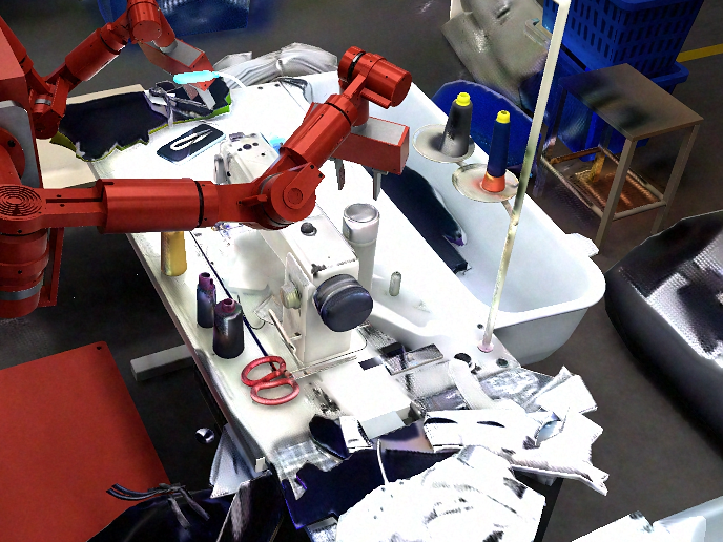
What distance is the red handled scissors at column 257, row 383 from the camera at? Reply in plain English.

Roughly 1.58 m.

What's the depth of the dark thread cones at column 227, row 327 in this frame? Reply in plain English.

Around 1.58 m.

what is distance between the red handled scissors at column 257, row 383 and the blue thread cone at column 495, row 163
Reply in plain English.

Around 0.52 m, point to point.

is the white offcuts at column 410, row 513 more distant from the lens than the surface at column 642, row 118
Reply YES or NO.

NO

